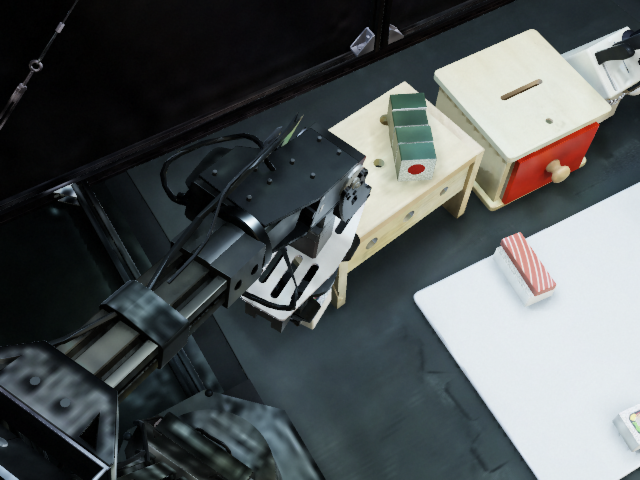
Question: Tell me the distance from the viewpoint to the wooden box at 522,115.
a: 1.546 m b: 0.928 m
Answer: b

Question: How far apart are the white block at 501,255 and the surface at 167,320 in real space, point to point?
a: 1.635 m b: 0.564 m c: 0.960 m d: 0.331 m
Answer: b

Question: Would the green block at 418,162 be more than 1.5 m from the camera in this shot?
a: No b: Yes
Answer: a

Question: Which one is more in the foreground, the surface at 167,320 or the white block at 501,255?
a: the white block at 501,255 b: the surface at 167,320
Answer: b

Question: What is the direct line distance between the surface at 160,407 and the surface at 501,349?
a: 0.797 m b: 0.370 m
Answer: b

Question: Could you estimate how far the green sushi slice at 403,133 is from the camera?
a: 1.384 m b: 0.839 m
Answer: b

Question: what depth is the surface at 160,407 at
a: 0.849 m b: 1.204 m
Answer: a

